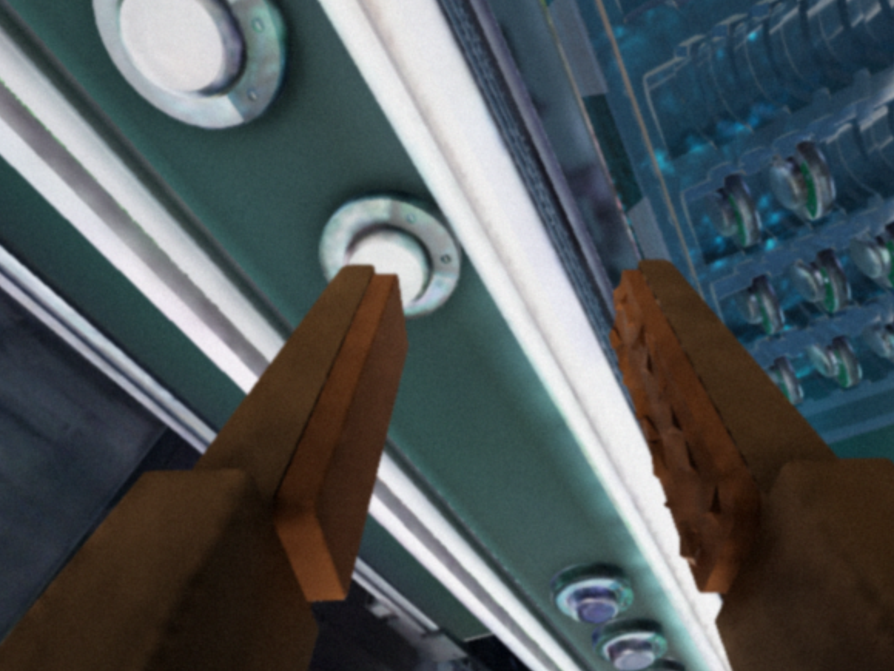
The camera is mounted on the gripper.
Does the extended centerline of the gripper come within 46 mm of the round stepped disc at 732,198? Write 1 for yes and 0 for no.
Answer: 0
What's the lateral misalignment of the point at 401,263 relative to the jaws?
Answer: left by 22 mm
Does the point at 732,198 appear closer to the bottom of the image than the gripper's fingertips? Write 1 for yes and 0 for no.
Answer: 0
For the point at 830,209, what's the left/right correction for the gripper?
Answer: right by 120 mm
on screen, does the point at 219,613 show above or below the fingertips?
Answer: below
